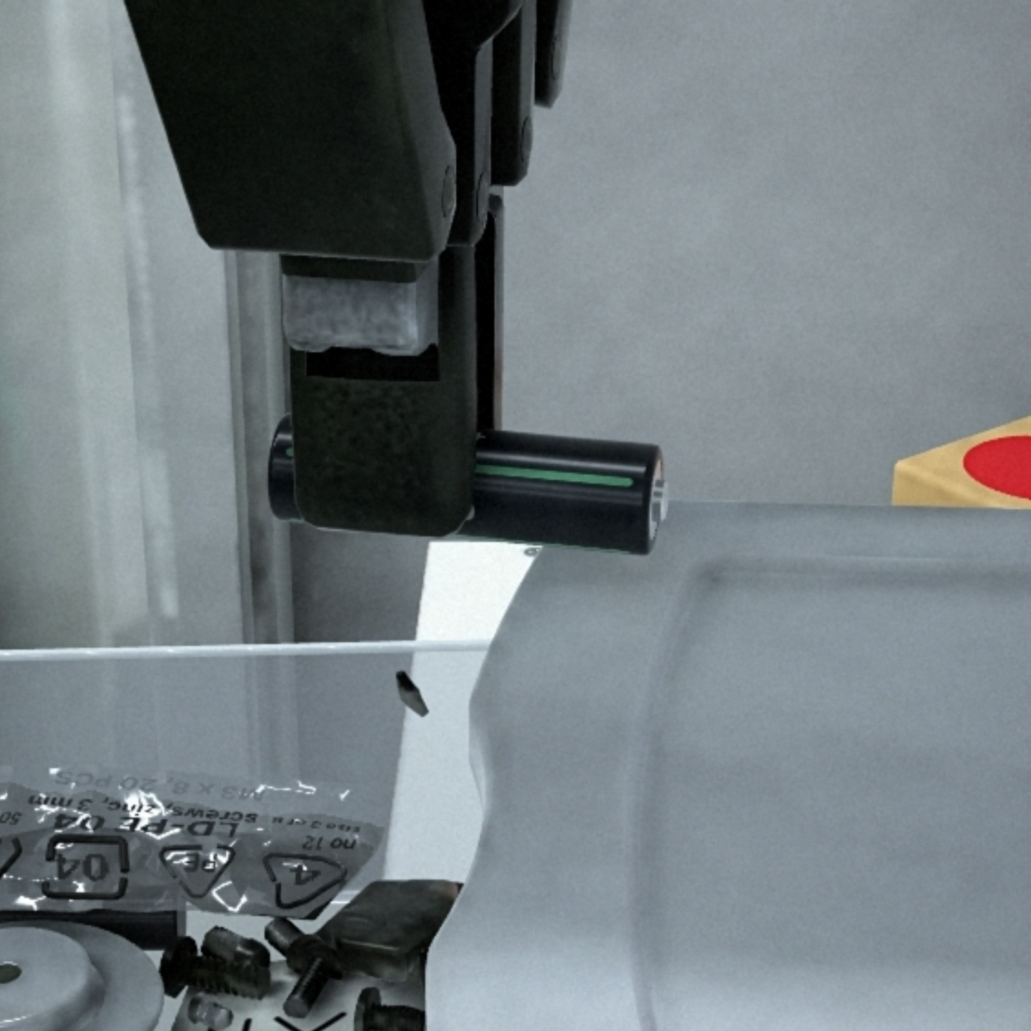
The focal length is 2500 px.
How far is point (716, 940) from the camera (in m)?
0.273
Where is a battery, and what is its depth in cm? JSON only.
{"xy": [632, 502], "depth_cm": 30.7}
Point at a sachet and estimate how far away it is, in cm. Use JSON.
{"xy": [4, 834], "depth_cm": 37.9}
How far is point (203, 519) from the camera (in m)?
1.349
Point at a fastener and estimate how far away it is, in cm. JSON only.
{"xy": [398, 1019], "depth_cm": 35.0}
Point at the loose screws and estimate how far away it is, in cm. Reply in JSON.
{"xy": [234, 973], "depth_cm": 36.2}
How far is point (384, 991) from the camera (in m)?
0.362
